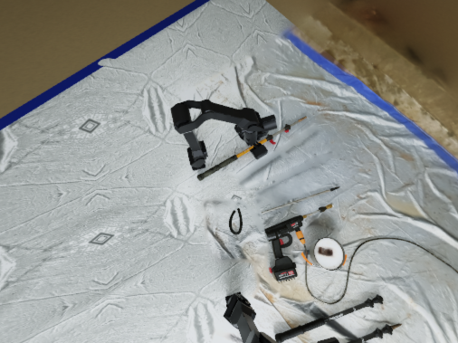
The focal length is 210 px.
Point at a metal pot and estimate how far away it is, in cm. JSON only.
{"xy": [335, 263], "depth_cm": 84.0}
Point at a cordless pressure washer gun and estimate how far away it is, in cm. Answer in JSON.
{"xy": [287, 270], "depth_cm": 81.8}
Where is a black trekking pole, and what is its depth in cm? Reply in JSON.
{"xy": [387, 329], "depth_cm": 80.5}
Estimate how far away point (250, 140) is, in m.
0.877
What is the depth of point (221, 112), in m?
0.660
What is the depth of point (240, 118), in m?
0.713
